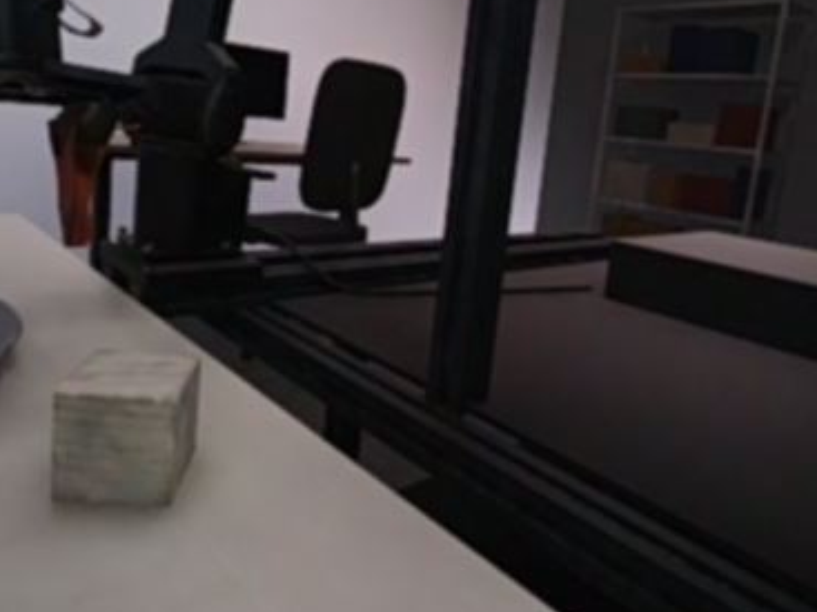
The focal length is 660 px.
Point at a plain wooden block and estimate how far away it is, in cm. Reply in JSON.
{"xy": [103, 459], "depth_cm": 26.9}
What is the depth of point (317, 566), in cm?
24.9
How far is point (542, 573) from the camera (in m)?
0.592
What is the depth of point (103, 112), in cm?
36.5
